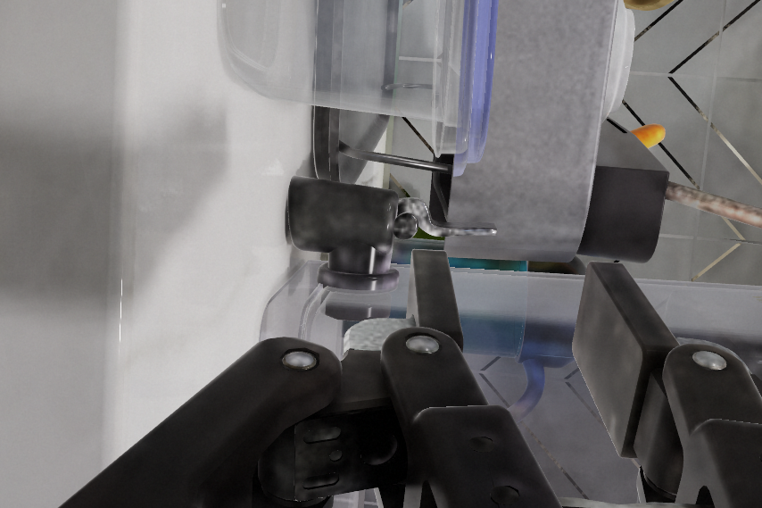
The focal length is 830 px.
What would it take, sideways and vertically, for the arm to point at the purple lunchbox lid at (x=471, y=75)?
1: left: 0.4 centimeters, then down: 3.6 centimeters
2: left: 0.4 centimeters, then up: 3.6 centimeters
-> 2
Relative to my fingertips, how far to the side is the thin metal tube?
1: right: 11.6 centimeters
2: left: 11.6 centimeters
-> 1
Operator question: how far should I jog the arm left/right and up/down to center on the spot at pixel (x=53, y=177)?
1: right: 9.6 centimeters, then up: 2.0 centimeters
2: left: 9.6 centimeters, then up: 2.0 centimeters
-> 2
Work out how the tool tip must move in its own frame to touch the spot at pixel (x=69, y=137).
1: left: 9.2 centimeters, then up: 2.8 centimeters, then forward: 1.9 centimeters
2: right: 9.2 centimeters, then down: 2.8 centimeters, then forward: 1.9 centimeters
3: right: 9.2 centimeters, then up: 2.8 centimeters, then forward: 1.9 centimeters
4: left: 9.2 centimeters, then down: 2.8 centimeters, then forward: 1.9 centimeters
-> 1
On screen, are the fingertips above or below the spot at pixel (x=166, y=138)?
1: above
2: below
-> 2
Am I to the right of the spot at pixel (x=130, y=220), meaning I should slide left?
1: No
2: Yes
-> 2
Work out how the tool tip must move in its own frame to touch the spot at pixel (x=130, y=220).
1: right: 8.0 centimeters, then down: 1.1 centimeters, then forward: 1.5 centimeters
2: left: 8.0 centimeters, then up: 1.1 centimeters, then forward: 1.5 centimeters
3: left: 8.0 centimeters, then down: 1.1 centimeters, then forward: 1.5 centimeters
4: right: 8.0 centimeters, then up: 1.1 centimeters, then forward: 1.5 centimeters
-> 2
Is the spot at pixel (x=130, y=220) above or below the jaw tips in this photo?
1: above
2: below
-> 1
